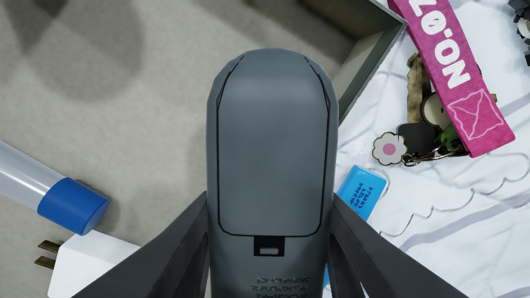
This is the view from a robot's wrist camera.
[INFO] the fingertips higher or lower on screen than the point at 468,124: lower
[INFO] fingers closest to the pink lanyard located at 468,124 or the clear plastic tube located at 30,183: pink lanyard
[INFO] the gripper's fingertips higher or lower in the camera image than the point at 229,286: higher
